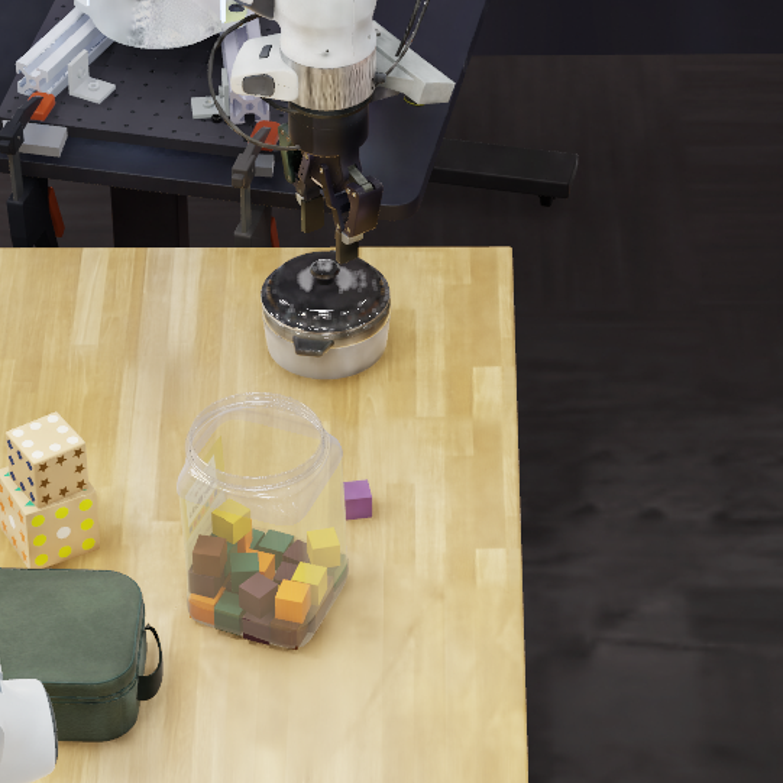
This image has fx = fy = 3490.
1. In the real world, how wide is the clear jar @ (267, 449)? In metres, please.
0.15 m.
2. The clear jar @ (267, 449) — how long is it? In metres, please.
0.22 m.
